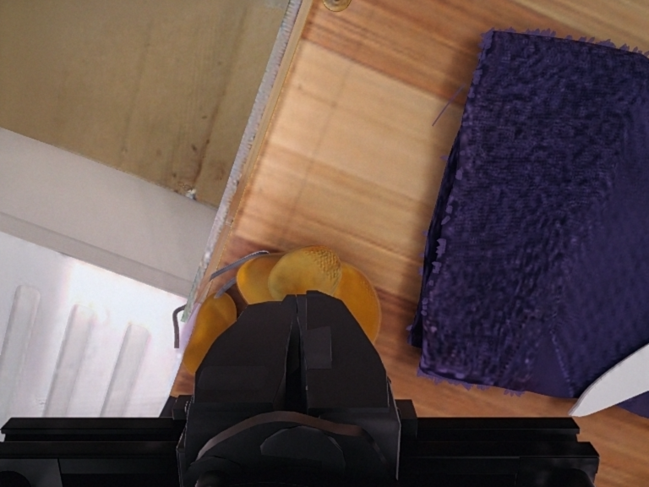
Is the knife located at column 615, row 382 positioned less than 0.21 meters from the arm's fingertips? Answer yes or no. Yes.
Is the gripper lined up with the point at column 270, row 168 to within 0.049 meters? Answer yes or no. Yes.
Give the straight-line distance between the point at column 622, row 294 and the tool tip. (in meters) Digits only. 0.101
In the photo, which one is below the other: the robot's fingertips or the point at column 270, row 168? The robot's fingertips.
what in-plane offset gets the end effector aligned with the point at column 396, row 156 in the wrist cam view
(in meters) 0.027 right / 0.039 up
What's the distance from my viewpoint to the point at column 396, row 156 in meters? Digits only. 0.153
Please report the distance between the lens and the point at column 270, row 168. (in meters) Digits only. 0.154
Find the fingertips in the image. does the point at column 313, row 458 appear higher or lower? Lower.
